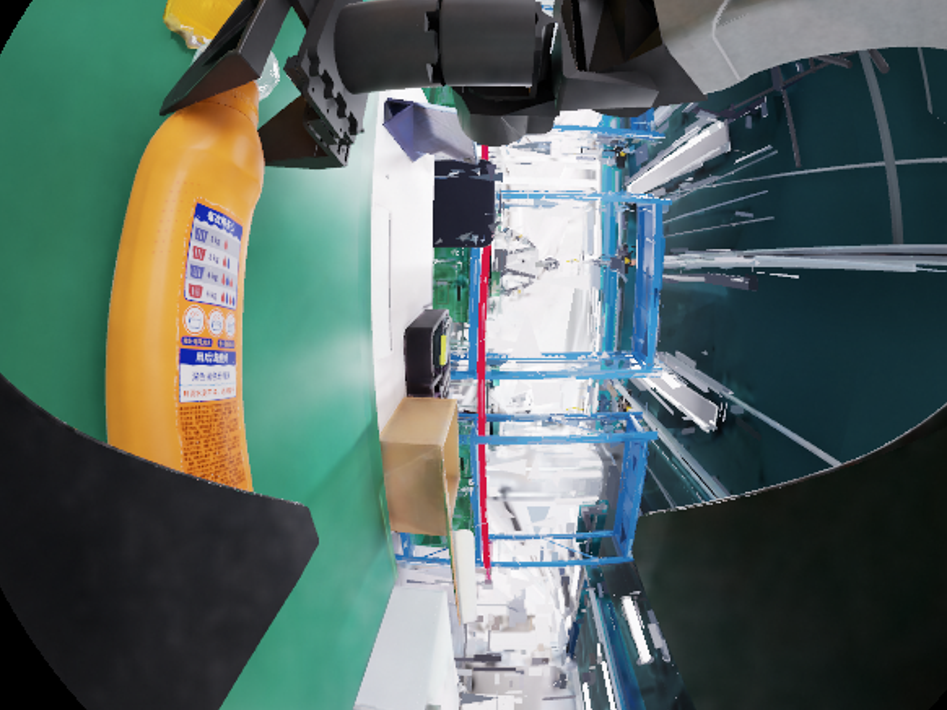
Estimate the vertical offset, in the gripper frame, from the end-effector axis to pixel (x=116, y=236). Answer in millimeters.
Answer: 78 mm up
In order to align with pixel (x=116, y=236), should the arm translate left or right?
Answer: Left
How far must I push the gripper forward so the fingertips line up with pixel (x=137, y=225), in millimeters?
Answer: Around 67 mm
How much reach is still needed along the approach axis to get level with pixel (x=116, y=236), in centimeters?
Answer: Around 7.8 cm
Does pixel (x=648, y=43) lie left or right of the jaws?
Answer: Right
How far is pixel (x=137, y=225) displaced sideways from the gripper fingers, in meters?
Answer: 0.167 m to the left
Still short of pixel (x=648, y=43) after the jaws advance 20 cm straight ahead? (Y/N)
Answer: N
